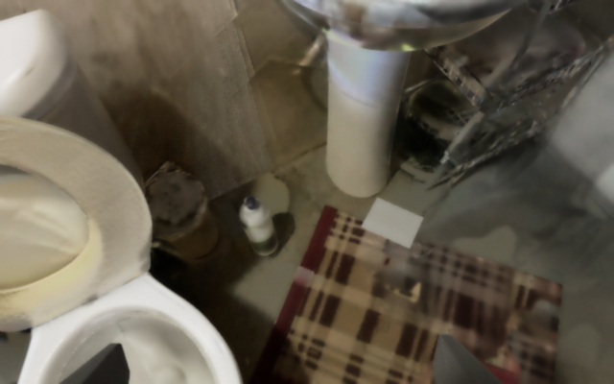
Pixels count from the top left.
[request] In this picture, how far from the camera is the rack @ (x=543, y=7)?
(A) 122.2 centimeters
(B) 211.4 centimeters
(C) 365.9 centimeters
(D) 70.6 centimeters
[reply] D
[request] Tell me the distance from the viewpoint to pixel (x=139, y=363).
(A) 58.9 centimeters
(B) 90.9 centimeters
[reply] B
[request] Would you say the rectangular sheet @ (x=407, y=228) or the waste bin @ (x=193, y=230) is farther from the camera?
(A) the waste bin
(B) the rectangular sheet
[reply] B
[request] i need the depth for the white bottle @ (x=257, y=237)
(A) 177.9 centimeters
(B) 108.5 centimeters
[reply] B
